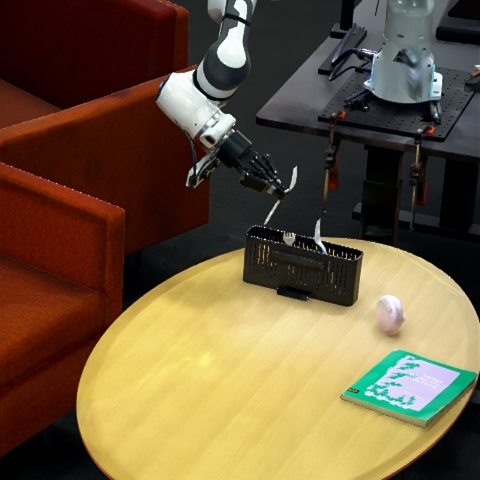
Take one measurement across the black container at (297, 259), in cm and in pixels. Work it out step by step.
Real size ~ 26.0 cm
Endpoints: (245, 247), (359, 275)
Size in the image = sqrt((359 - 245)**2 + (275 - 247)**2) = 117 px
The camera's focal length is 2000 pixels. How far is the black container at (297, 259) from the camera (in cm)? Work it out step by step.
Depth = focal length * real size / size in the image = 2000 * 26.0 / 117 = 444.4 cm
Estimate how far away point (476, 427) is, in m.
4.929
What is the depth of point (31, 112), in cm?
551.7
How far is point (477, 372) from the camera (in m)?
4.059
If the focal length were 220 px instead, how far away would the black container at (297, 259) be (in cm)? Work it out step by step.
Depth = focal length * real size / size in the image = 220 * 26.0 / 117 = 48.9 cm
